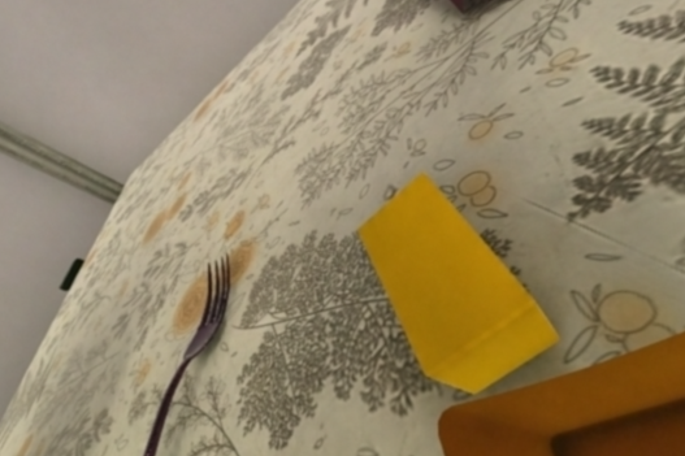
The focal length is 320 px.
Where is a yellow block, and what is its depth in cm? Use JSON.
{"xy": [441, 321], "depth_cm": 6.6}
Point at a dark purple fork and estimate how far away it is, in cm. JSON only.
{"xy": [203, 331], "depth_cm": 17.1}
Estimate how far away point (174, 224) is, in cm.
29.0
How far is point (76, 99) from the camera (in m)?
0.45
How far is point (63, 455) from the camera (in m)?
0.22
